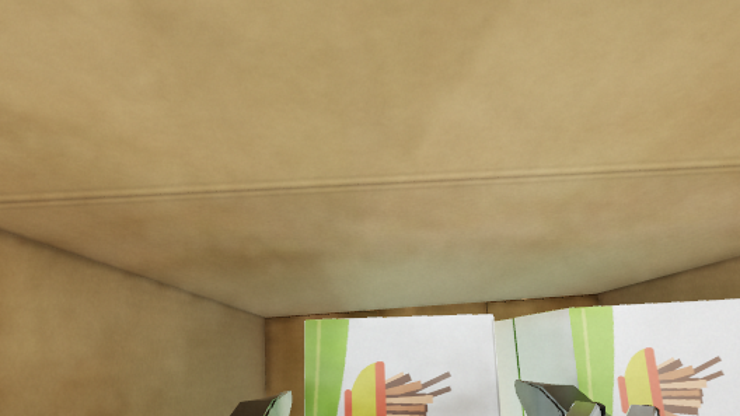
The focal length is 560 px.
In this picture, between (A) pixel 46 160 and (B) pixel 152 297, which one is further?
(B) pixel 152 297

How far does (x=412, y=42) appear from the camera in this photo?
7.7cm

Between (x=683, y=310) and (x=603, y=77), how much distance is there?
158mm

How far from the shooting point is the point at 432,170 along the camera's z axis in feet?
0.409

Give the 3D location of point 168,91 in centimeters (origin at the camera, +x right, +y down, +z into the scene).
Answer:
(-3.1, -1.8, 8.7)

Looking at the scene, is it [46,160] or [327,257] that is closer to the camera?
[46,160]

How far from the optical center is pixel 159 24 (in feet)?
0.232

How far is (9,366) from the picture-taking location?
6.18 inches

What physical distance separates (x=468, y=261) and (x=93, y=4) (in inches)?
8.13

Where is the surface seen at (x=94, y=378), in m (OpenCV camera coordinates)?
(-0.098, 0.061, 0.200)

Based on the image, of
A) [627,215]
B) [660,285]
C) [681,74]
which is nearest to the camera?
[681,74]

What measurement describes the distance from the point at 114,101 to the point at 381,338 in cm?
14.4

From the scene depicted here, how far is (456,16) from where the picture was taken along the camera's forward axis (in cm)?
7.1

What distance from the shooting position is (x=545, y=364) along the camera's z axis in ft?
0.797

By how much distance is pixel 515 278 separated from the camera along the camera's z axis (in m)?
0.323

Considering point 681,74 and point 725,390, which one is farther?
point 725,390

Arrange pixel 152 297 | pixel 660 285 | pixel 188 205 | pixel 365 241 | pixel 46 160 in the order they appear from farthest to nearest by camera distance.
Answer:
pixel 660 285 → pixel 152 297 → pixel 365 241 → pixel 188 205 → pixel 46 160

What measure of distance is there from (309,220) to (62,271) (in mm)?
89

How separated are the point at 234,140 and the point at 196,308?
229 mm

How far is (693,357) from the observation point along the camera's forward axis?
205 mm

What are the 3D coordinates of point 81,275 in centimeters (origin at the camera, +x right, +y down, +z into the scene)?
(-10.1, 2.4, 19.8)

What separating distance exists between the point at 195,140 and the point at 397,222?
0.261ft

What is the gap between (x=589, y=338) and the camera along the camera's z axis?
0.682ft
